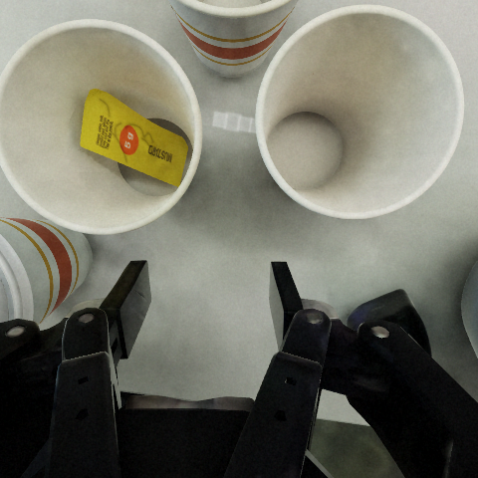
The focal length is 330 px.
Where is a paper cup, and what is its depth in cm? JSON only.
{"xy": [329, 147], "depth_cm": 24.7}
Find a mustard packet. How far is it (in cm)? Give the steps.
Location: (116, 137)
Endpoints: (83, 115), (186, 158)
Apparent span = sqrt((186 - 83)^2 + (158 - 115)^2) = 112 px
True span: about 7.4 cm
Distance from the camera = focal length * true span / apparent span = 330 * 7.4 / 112 = 21.8 cm
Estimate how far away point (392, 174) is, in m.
0.173
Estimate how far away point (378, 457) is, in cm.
129.6
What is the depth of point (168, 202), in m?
0.144
